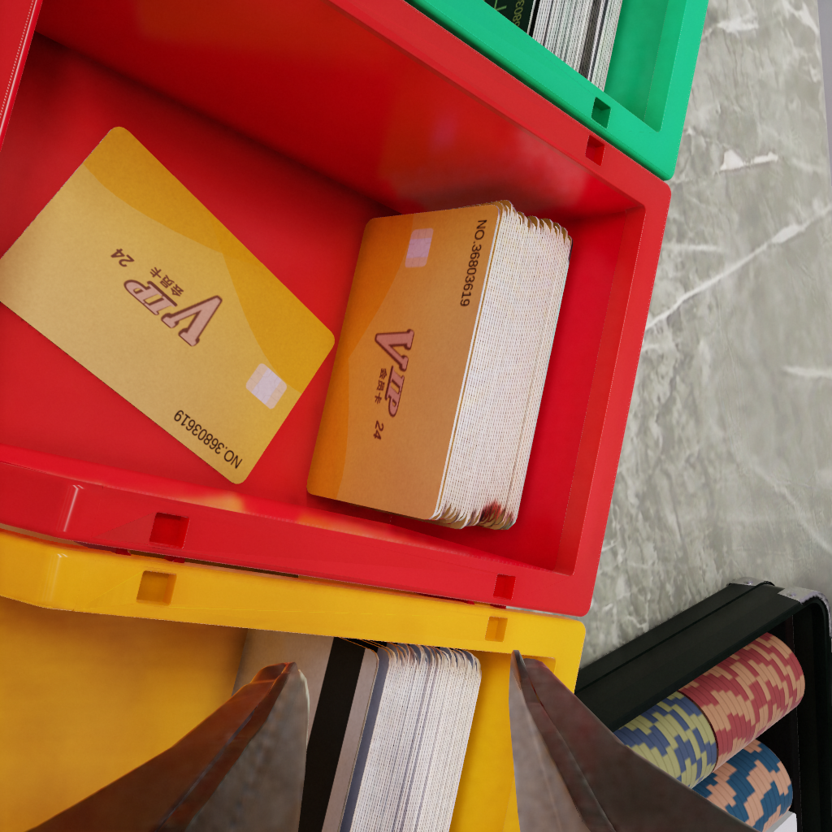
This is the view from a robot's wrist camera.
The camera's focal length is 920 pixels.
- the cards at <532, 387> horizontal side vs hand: Right.
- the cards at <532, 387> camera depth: 256 mm.
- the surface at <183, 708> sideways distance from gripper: Left 63 mm.
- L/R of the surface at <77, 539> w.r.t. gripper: Left.
